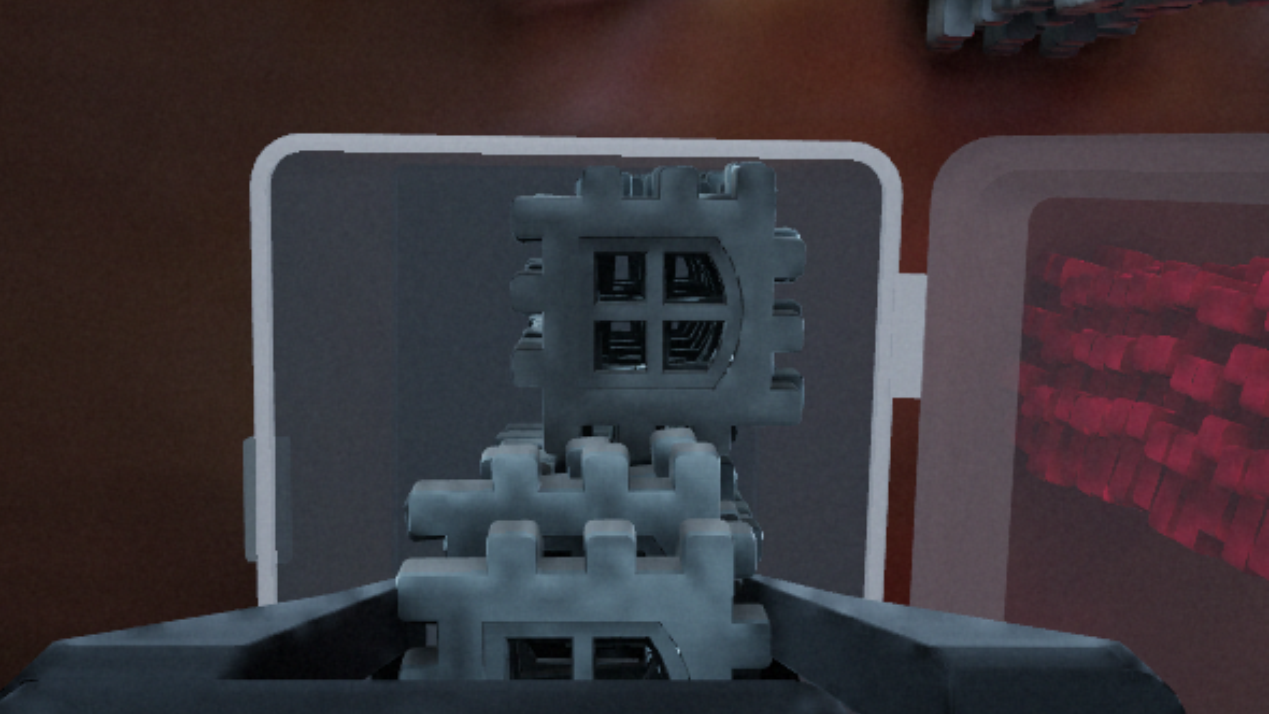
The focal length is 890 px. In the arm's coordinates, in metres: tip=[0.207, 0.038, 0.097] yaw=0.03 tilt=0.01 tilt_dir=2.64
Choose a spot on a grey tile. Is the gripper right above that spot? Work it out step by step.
Grey tile: pixel (588, 222)
Going straight down, the gripper lands at: (584, 559)
Offset right in the picture ≈ 0.001 m
Offset up in the picture ≈ 0.064 m
Picture right, in the arm's axes = (cos(yaw), sin(yaw)) = (cos(0.03), sin(0.03)) = (1.000, 0.030)
Picture up, in the arm's axes = (-sin(yaw), cos(yaw)) = (-0.030, 1.000)
Move = offset right * picture right + offset up * picture up = 0.001 * (1.000, 0.030) + 0.064 * (-0.030, 1.000) = (-0.001, 0.064) m
Target = tip + move = (0.207, 0.038) + (-0.001, 0.064) = (0.206, 0.102) m
Length of the move = sqrt((-0.001)^2 + 0.064^2) = 0.064 m
Lined up (within 0.02 m)? 0.064 >= 0.02, so no
